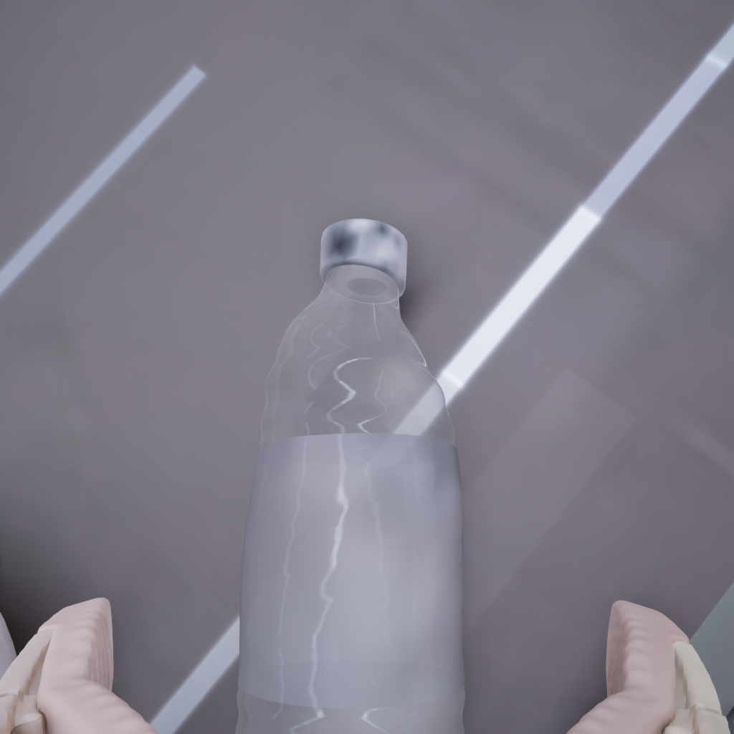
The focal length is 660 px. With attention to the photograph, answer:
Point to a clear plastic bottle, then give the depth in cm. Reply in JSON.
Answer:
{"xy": [350, 378], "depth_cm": 18.1}

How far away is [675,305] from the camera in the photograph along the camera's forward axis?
237mm

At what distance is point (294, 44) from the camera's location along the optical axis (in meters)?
0.296

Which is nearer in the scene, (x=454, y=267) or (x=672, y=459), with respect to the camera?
(x=672, y=459)

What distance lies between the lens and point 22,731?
11.5 cm

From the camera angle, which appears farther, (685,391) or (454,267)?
(454,267)

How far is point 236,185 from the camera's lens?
0.921ft

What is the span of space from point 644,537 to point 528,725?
0.071 m

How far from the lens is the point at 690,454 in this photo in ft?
0.730

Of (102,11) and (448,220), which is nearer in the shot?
(448,220)

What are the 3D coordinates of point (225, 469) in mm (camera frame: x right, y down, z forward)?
(-53, 39, 248)

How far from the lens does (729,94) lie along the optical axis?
0.837 ft

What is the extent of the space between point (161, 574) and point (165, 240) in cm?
13.5

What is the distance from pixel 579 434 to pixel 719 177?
4.41 inches

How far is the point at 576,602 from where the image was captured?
0.216m

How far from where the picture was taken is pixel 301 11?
300mm

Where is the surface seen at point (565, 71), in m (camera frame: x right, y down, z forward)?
(0.081, -0.121, 0.269)

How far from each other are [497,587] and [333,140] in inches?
7.43
